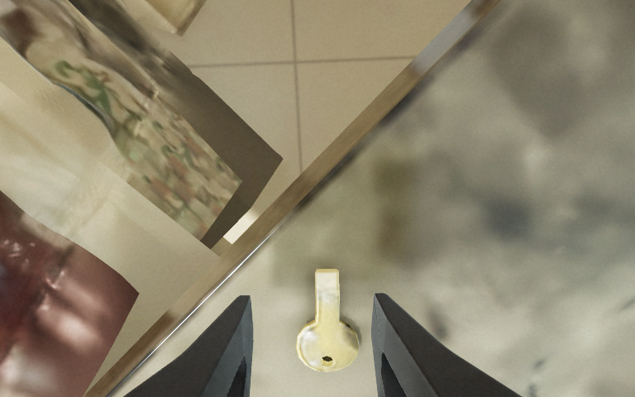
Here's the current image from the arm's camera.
Calculate the distance from the small brass key at (329, 343) to the point at (64, 331). (Unit: centimeters) No need to be exact.
33
Looking at this photo, what's the depth of the point at (302, 333) (centimeters)? No need to be exact.
13
Find the depth of the small brass key at (329, 343). (Unit: centimeters) No need to be exact.
13
Taking depth into account, what's the distance between the point at (54, 331) and the point at (40, 241) (centimeters)? No need to be exact.
9
